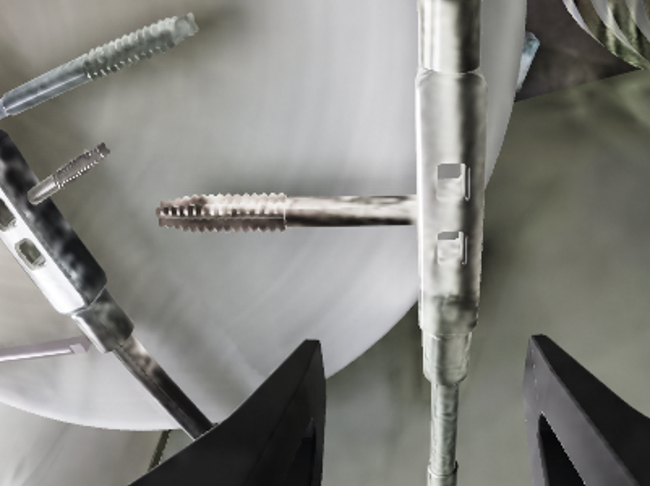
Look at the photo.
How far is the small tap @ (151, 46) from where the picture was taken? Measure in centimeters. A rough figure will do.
Around 10 centimeters
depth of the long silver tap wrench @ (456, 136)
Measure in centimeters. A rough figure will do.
Around 10 centimeters
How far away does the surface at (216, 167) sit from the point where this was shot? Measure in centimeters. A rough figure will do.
Around 12 centimeters
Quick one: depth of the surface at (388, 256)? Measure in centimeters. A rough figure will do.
Around 13 centimeters
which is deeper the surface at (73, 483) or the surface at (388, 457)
The surface at (73, 483)
